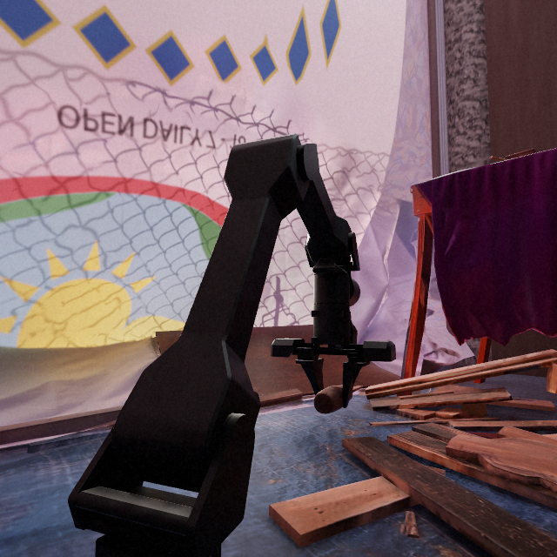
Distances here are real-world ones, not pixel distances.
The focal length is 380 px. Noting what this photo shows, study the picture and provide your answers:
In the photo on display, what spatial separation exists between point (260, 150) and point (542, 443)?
528mm

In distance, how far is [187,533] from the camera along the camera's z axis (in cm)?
18.1

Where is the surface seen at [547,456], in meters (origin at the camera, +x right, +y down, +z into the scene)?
(0.327, 0.216, 0.461)

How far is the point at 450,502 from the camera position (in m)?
0.350

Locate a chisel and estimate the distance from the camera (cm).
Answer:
(330, 403), 53.4 cm

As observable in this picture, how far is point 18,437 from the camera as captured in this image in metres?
0.551

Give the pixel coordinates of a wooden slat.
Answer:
[547, 406]

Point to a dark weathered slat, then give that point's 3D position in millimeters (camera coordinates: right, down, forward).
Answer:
[487,529], at (168, 202, 306)

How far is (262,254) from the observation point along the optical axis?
1.038 ft

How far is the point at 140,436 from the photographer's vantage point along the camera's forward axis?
222 millimetres

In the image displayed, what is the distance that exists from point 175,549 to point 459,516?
0.256 metres

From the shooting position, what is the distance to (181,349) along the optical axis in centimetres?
26.0

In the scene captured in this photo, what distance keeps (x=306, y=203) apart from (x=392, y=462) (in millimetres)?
334

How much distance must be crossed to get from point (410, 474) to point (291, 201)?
12.54 inches

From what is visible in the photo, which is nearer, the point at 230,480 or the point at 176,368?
the point at 230,480

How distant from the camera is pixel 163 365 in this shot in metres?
0.254

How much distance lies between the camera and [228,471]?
0.211 m

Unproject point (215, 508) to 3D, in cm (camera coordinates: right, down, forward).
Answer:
(-3.3, 12.0, 19.8)

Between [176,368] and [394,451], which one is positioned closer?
[176,368]

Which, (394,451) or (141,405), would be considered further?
(394,451)
